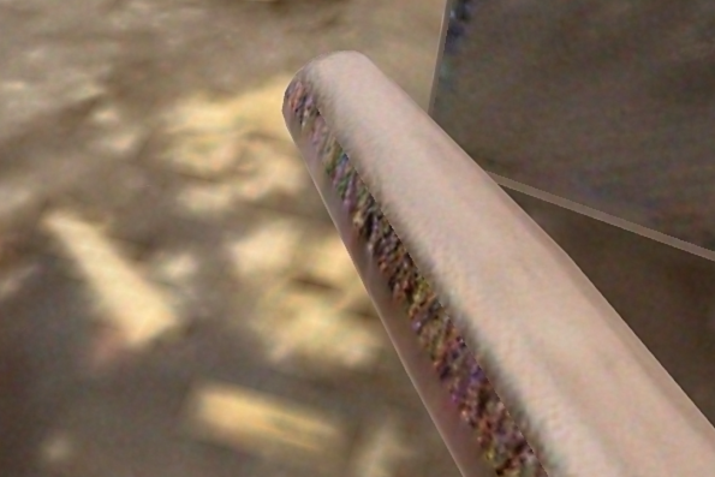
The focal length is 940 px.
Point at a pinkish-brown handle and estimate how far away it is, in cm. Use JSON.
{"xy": [520, 367], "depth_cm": 19.2}
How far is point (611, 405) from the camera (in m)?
0.181
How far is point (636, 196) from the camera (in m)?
0.258
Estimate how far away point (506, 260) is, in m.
0.210
